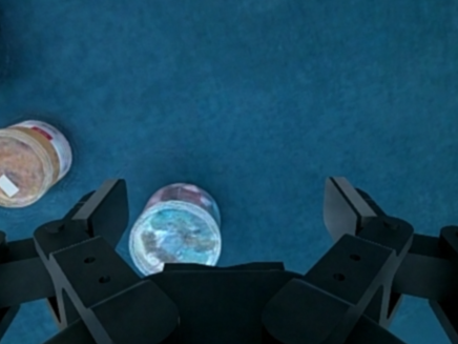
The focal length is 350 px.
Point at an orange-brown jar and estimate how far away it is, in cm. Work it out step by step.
Position in the image: (64, 159)
Edges: (26, 121), (66, 172)
Span in pixels = √((66 - 26)² + (172 - 121)²) = 65 px
True span ≈ 7.2 cm
Depth = focal length × true span / span in pixels = 350 × 7.2 / 65 = 38.8 cm
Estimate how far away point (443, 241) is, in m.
0.10
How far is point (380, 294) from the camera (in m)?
0.08
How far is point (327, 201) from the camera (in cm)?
14.6
